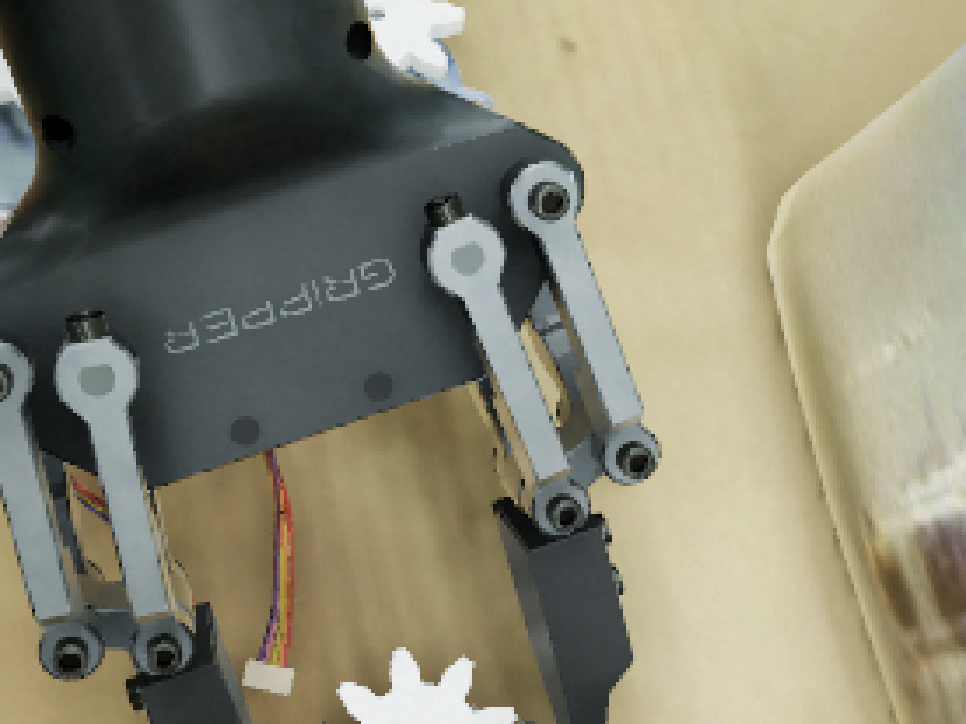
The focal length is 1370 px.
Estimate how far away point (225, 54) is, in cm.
16.6
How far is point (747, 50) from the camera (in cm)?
29.3
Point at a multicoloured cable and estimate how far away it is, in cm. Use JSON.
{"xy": [281, 540], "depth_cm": 25.6}
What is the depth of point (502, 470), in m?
0.222
